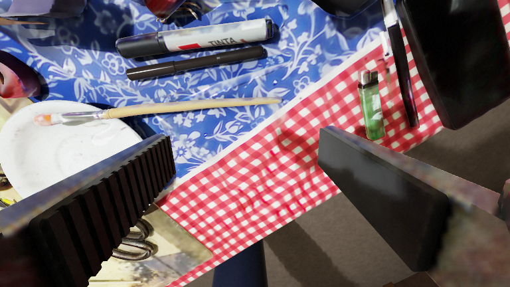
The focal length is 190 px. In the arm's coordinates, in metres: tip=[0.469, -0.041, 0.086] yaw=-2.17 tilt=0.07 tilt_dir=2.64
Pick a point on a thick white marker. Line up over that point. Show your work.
Thick white marker: at (210, 33)
Where the gripper would land: (245, 106)
Error right in the picture ≈ -0.028 m
Error up in the picture ≈ 0.071 m
Picture right, in the arm's axes = (cos(yaw), sin(yaw)) = (cos(-2.17), sin(-2.17)) = (-0.564, -0.826)
Picture up, in the arm's axes = (-sin(yaw), cos(yaw)) = (0.826, -0.564)
Move = error right × picture right + error up × picture up = -0.028 × (-0.564, -0.826) + 0.071 × (0.826, -0.564) = (0.074, -0.017) m
Goal = tip + move = (0.469, -0.041) + (0.074, -0.017) = (0.543, -0.058) m
Length of the move = √(0.074² + (-0.017)²) = 0.076 m
Lined up before moving (within 0.02 m)? 0.076 ≥ 0.02, so no
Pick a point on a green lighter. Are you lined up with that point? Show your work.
Green lighter: at (365, 84)
Where the gripper would land: (245, 106)
Error right in the picture ≈ 0.129 m
Error up in the picture ≈ 0.019 m
Picture right, in the arm's axes = (cos(yaw), sin(yaw)) = (cos(-2.17), sin(-2.17)) = (-0.564, -0.826)
Picture up, in the arm's axes = (-sin(yaw), cos(yaw)) = (0.826, -0.564)
Move = error right × picture right + error up × picture up = 0.129 × (-0.564, -0.826) + 0.019 × (0.826, -0.564) = (-0.057, -0.117) m
Goal = tip + move = (0.469, -0.041) + (-0.057, -0.117) = (0.412, -0.158) m
Length of the move = √((-0.057)² + (-0.117)²) = 0.130 m
Lined up (within 0.02 m)? 0.130 ≥ 0.02, so no
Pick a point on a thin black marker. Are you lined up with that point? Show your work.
Thin black marker: at (189, 65)
Where the gripper would land: (245, 106)
Error right in the picture ≈ -0.053 m
Error up in the picture ≈ 0.045 m
Picture right, in the arm's axes = (cos(yaw), sin(yaw)) = (cos(-2.17), sin(-2.17)) = (-0.564, -0.826)
Picture up, in the arm's axes = (-sin(yaw), cos(yaw)) = (0.826, -0.564)
Move = error right × picture right + error up × picture up = -0.053 × (-0.564, -0.826) + 0.045 × (0.826, -0.564) = (0.067, 0.018) m
Goal = tip + move = (0.469, -0.041) + (0.067, 0.018) = (0.536, -0.023) m
Length of the move = √(0.067² + 0.018²) = 0.069 m
Lined up (within 0.02 m)? 0.069 ≥ 0.02, so no
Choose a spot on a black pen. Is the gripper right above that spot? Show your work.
Black pen: at (399, 57)
Where the gripper would land: (245, 106)
Error right in the picture ≈ 0.163 m
Error up in the picture ≈ 0.043 m
Picture right, in the arm's axes = (cos(yaw), sin(yaw)) = (cos(-2.17), sin(-2.17)) = (-0.564, -0.826)
Picture up, in the arm's axes = (-sin(yaw), cos(yaw)) = (0.826, -0.564)
Move = error right × picture right + error up × picture up = 0.163 × (-0.564, -0.826) + 0.043 × (0.826, -0.564) = (-0.056, -0.159) m
Goal = tip + move = (0.469, -0.041) + (-0.056, -0.159) = (0.413, -0.200) m
Length of the move = √((-0.056)² + (-0.159)²) = 0.169 m
Lined up (within 0.02 m)? 0.169 ≥ 0.02, so no
